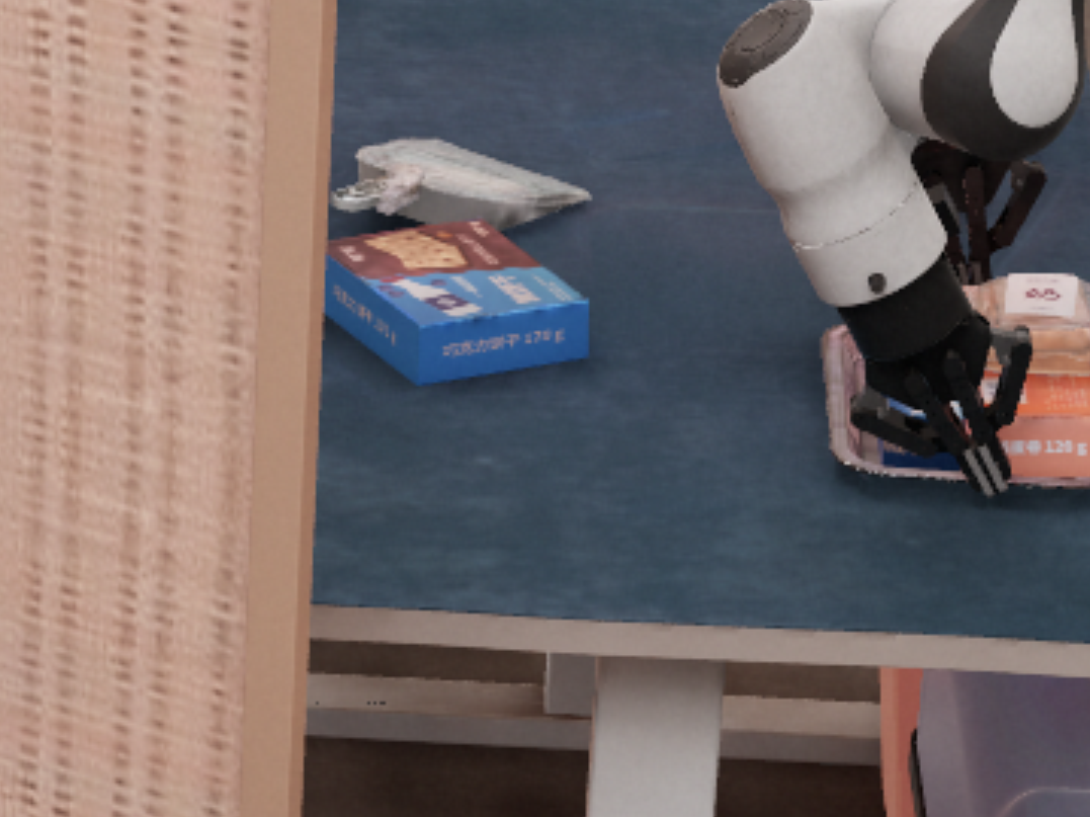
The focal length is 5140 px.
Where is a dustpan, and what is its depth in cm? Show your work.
Location: (426, 174)
Edge pixels: (358, 170), (570, 204)
Span in pixels = √((570 − 358)² + (204 − 170)²) = 215 px
Actual span ≈ 15.5 cm
Distance = focal length × actual span ÷ span in pixels = 5140 × 15.5 ÷ 215 = 370.6 cm
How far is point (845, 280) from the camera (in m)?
3.148
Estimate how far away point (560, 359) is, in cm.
346.2
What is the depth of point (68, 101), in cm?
276.8
